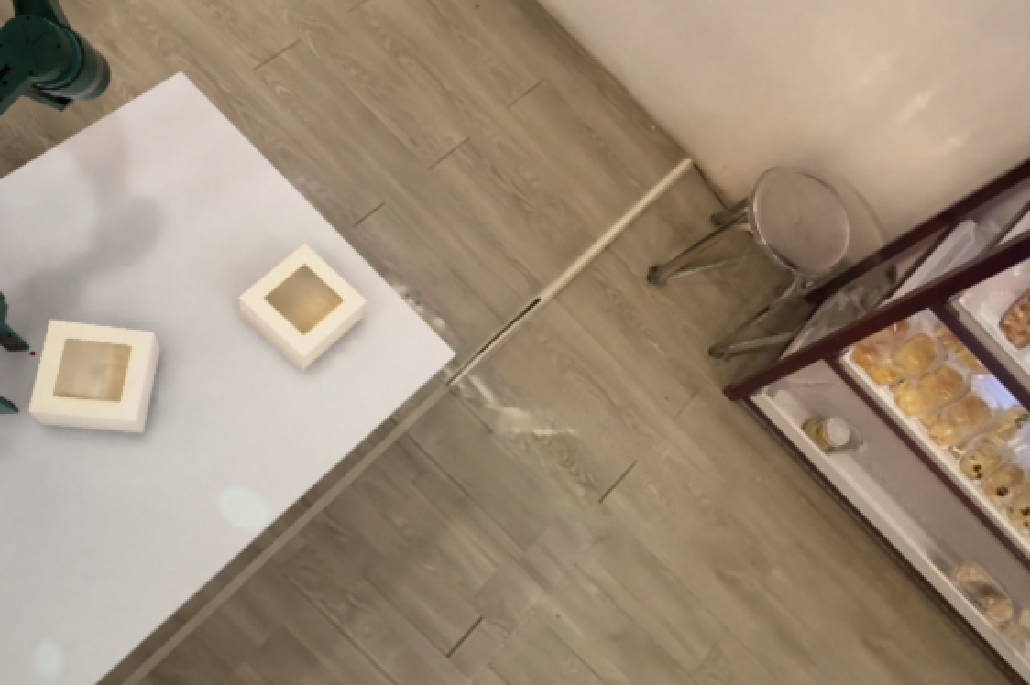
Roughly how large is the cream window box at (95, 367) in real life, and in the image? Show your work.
Physical size ≈ 13.6 cm
Endpoints: (88, 428), (101, 326)
Size in pixels = √((101 - 88)² + (428 - 326)²) = 103 px
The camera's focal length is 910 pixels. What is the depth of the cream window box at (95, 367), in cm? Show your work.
Depth = focal length × physical size / size in pixels = 910 × 13.6 / 103 = 120.2 cm
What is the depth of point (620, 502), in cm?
232.5
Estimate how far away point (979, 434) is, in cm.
212.9
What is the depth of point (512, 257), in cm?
242.2
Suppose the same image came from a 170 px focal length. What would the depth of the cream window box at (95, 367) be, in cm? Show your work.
Depth = focal length × physical size / size in pixels = 170 × 13.6 / 103 = 22.4 cm
